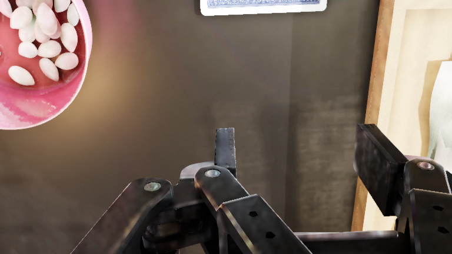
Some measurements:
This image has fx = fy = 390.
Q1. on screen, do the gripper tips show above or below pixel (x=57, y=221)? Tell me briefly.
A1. In the 2D image, the gripper tips are above pixel (x=57, y=221).

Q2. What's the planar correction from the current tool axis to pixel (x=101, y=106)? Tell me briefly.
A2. Go 126 millimetres left and 30 millimetres down.

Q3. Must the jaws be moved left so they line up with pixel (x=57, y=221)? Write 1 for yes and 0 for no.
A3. 1

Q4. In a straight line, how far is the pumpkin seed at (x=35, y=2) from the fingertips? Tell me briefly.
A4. About 204 millimetres from the pumpkin seed at (x=35, y=2).

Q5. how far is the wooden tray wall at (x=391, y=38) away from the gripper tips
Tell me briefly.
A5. My estimate: 136 millimetres.

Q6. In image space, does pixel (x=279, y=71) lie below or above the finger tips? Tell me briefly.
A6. Pixel (x=279, y=71) appears above the finger tips in the photo.

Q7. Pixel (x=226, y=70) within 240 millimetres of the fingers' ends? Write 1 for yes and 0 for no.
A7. 1

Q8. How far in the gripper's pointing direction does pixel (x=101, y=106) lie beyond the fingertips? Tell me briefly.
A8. Around 132 millimetres forward.

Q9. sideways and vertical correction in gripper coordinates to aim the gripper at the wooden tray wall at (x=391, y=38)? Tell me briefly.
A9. Move the gripper 81 millimetres right and 27 millimetres up.

